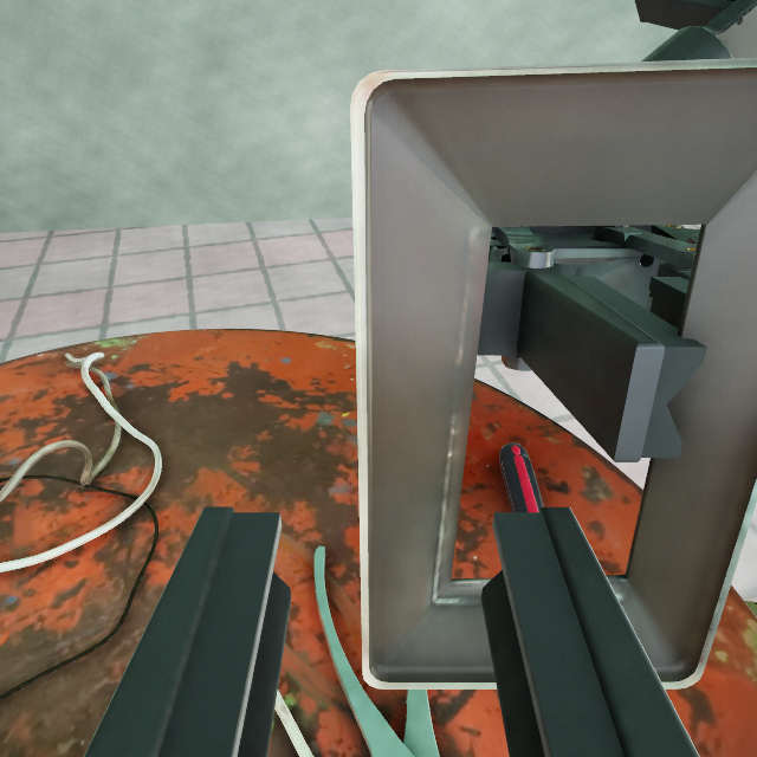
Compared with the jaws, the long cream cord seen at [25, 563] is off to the left.
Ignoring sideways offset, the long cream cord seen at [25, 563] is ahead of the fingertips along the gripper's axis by 15.2 centimetres.
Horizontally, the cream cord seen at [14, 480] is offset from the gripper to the left.
